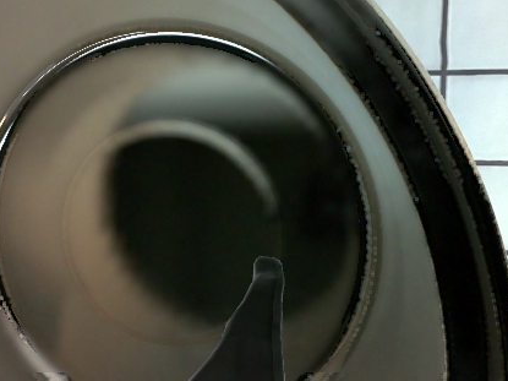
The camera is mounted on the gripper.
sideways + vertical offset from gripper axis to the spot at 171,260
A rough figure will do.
0.08 metres to the left; 0.05 metres down.
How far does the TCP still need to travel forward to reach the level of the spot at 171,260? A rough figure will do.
0.09 metres.
